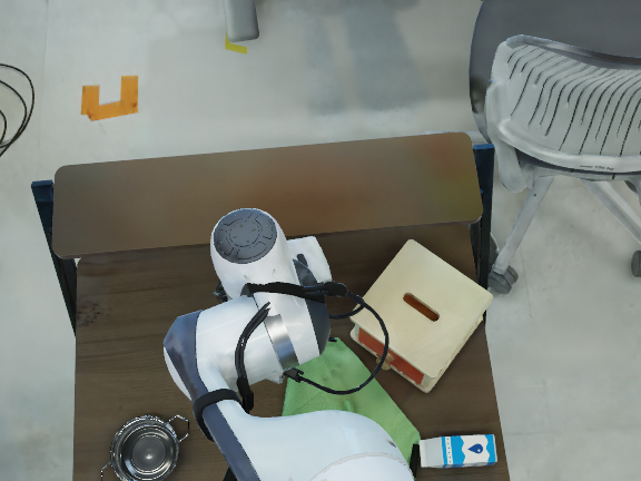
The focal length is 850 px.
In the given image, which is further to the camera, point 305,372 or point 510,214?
point 510,214

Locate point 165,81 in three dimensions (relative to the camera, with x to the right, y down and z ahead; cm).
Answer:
(-41.9, -42.8, 228.3)

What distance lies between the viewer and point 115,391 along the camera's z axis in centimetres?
127.4

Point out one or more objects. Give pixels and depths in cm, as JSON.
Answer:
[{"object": "grey office chair", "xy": [605, 91], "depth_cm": 150.3}, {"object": "wooden box", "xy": [460, 300], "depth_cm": 119.8}, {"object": "silver pot", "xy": [144, 451], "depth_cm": 123.8}]

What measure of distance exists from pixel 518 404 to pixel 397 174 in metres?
0.913

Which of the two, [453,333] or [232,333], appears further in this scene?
[453,333]

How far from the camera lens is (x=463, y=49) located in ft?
7.534

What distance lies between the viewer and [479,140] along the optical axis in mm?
2039

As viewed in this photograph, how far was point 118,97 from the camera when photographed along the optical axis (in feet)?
7.446

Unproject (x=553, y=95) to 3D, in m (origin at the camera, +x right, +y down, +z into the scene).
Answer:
(0.430, -0.268, 1.556)

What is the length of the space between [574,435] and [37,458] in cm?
123.0

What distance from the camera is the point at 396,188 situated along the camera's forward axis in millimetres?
1247

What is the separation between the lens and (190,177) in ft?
4.141

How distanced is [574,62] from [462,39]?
1005 millimetres

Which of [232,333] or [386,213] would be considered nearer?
[232,333]

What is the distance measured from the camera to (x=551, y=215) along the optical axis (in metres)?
2.119

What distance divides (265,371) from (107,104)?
5.022 ft

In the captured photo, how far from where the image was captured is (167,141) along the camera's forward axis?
7.278 ft
